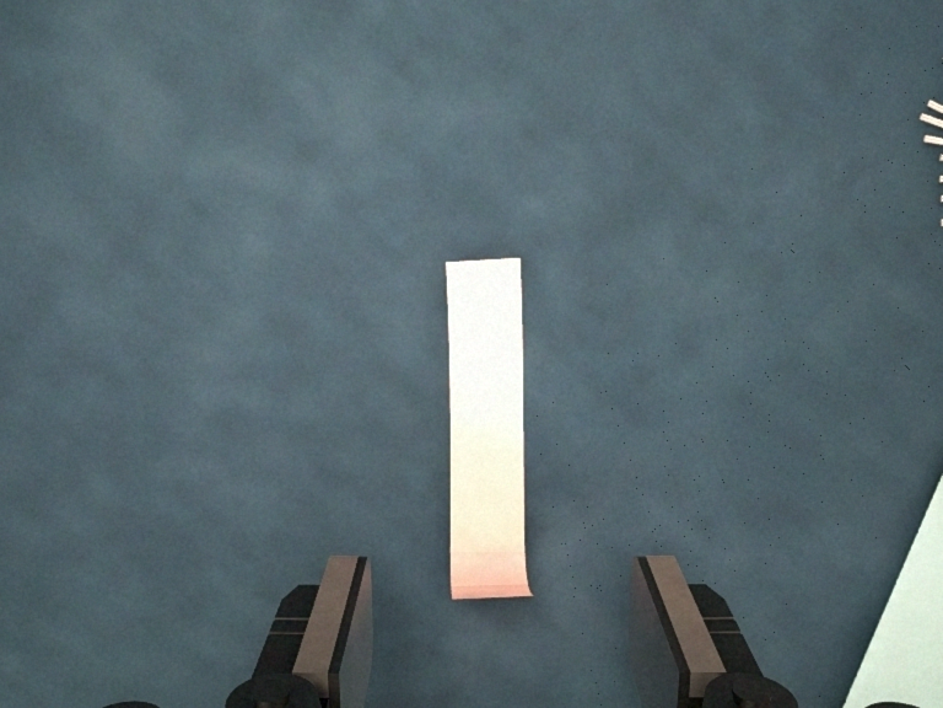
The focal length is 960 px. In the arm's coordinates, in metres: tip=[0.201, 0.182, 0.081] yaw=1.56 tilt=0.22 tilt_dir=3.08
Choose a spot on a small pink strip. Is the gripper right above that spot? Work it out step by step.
Small pink strip: at (486, 554)
Going straight down, the gripper lands at: (499, 596)
Error right in the image: about -0.002 m
Error up in the image: about 0.004 m
Image right, in the arm's axes = (cos(yaw), sin(yaw)) = (cos(1.56), sin(1.56)) = (0.011, 1.000)
Image up, in the arm's axes = (-sin(yaw), cos(yaw)) = (-1.000, 0.011)
Move = error right * image right + error up * image up = -0.002 * (0.011, 1.000) + 0.004 * (-1.000, 0.011) = (-0.004, -0.002) m
Goal = tip + move = (0.201, 0.182) + (-0.004, -0.002) = (0.197, 0.180) m
Distance to move = sqrt((-0.004)^2 + (-0.002)^2) = 0.004 m
Lined up (within 0.02 m)? 0.004 < 0.02, so yes
